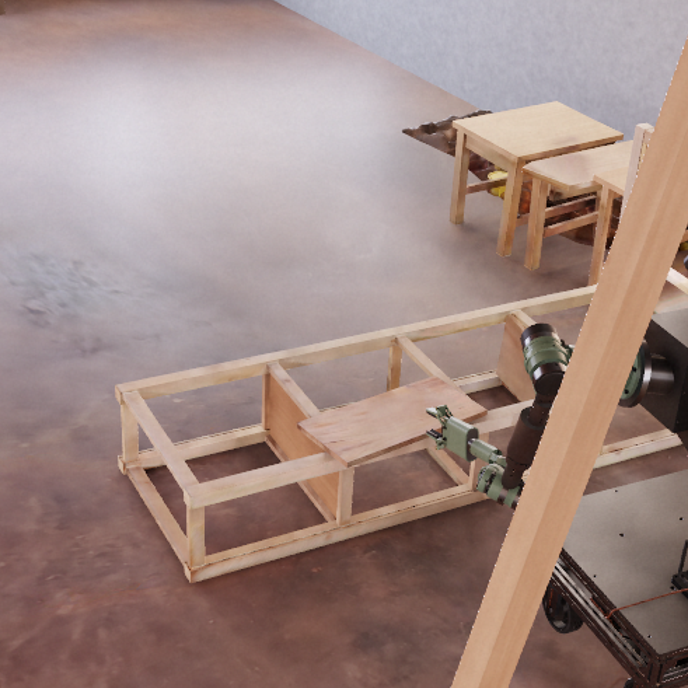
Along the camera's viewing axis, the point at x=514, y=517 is 1.88 m out.
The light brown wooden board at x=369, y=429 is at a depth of 3.83 m.
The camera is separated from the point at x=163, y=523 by 3.88 m.
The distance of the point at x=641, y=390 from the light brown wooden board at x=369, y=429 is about 1.07 m.
